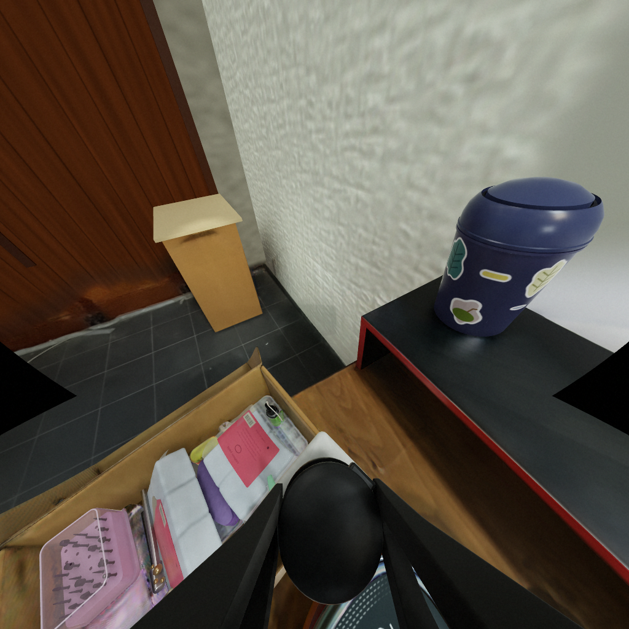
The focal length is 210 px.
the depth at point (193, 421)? Its depth is about 32.8 centimetres.
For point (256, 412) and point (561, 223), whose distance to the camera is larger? Point (256, 412).
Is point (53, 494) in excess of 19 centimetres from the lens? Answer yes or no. yes
